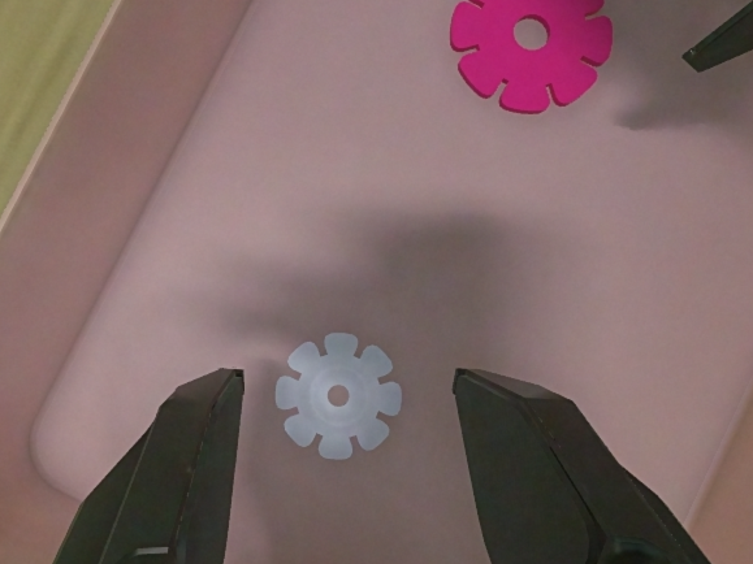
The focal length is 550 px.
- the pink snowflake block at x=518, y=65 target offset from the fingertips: 4 cm to the right, 5 cm up, 7 cm forward
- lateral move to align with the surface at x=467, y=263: 3 cm to the right
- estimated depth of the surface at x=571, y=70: 14 cm
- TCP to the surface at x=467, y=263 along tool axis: 4 cm
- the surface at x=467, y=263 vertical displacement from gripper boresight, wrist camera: 1 cm up
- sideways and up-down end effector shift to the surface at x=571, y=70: 6 cm to the right, 5 cm up
